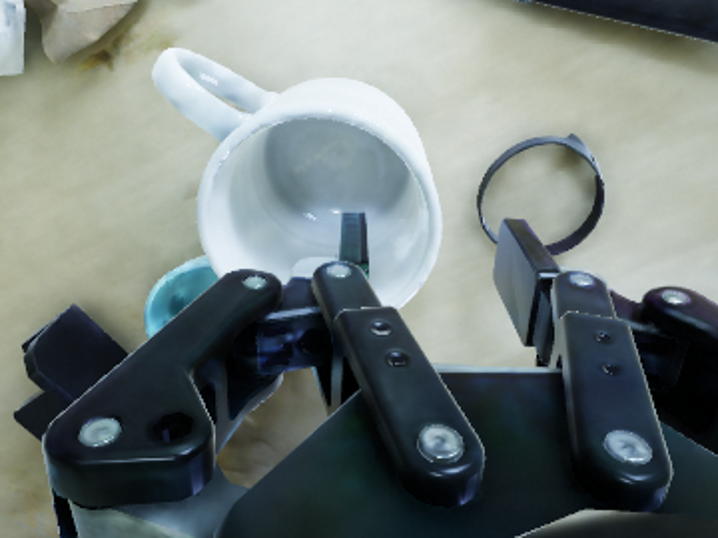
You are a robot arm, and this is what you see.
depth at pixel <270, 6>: 25 cm
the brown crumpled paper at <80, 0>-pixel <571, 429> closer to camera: pixel <571, 429>
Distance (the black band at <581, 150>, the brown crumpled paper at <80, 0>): 23 cm
